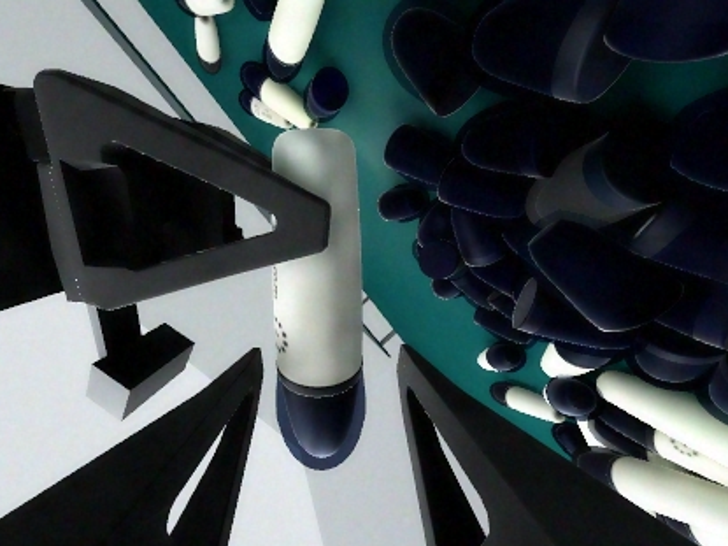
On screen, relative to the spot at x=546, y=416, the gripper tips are higher.
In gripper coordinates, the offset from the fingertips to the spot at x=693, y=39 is 99 millimeters right, 101 millimeters up and 20 millimeters forward.
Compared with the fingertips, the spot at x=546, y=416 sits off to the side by 300 millimeters right.
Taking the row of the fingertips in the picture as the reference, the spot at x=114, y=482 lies below it.
